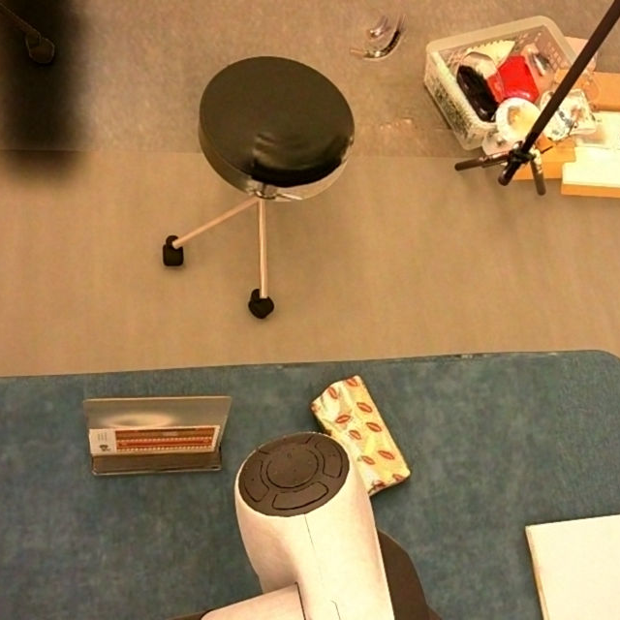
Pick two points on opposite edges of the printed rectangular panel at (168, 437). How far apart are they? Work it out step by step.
Actual size ≈ 13.9 cm
Endpoints: (90, 441), (216, 436)
Size in pixels = √((216 - 90)² + (441 - 436)²) = 126 px
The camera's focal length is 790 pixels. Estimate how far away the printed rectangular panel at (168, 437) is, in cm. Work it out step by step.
Depth = focal length × actual size / size in pixels = 790 × 13.9 / 126 = 87.2 cm
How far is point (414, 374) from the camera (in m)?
1.08
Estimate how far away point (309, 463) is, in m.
0.49
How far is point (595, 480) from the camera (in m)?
1.09
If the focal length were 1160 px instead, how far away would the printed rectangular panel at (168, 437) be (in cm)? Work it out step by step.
Depth = focal length × actual size / size in pixels = 1160 × 13.9 / 126 = 128.0 cm
